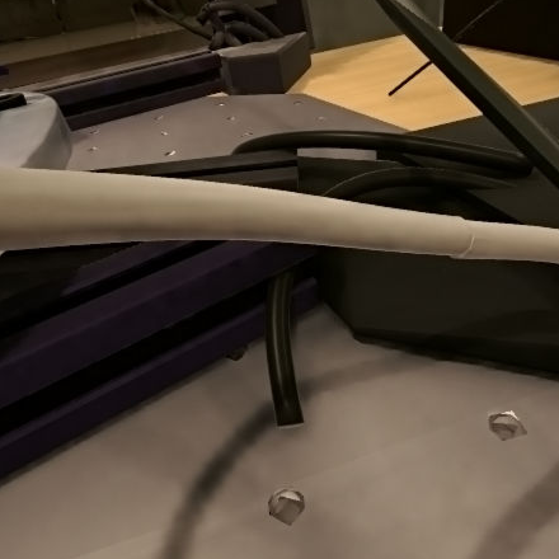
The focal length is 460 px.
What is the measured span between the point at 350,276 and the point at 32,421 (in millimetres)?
71

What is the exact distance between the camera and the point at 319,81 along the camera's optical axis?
0.356 metres

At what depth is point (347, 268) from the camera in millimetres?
108

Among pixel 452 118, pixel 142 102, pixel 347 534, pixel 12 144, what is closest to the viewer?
pixel 347 534

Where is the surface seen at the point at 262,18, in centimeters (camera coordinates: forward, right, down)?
(35.6, -1.4, -20.8)

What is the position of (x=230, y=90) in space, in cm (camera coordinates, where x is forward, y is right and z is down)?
(33.9, -3.7, -14.3)

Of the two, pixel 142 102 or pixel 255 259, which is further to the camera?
pixel 142 102

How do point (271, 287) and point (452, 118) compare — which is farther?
point (452, 118)

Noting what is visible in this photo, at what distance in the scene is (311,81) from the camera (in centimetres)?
35.9

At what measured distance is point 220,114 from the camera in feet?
0.914

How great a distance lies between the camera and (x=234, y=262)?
9.2 cm

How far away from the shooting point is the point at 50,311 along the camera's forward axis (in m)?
0.093

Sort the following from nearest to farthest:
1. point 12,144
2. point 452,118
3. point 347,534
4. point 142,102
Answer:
point 347,534
point 12,144
point 452,118
point 142,102

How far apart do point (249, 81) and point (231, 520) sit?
31.0cm

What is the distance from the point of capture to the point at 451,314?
9.5 cm

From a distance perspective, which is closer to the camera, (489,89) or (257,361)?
(489,89)

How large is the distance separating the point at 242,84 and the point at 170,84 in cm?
5.1

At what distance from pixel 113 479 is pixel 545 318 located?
8.6cm

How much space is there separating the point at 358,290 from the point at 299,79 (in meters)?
0.315

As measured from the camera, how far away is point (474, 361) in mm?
98

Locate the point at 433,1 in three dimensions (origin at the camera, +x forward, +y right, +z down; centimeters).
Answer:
(102.0, 34.7, -62.7)

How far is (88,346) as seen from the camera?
81mm
